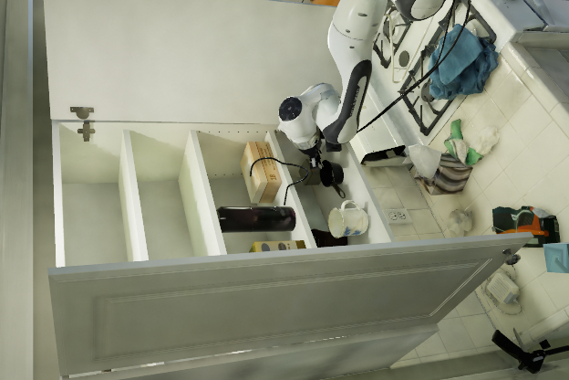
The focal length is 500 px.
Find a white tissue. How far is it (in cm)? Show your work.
Position in the image: (429, 162)
Endpoints: (409, 155), (438, 166)
Size in the image = √((438 - 409)² + (166 - 155)²) = 31 px
Actual size ≈ 10.2 cm
Distance = focal length · actual size / size in the image = 500 · 10.2 / 31 = 164.5 cm
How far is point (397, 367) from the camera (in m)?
1.50
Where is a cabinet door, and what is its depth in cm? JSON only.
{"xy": [113, 317], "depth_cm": 84.1}
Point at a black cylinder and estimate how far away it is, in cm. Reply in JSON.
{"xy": [254, 216], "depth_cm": 141.6}
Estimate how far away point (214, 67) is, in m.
1.41
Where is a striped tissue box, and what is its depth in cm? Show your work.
Position in the image: (455, 174)
Endpoints: (431, 195), (453, 157)
Size in the image = √((453 - 431)² + (195 - 157)²) = 44 px
Actual size ≈ 16.3 cm
Distance = focal length · actual size / size in the image = 500 · 16.3 / 44 = 185.2 cm
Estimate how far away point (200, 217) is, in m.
1.47
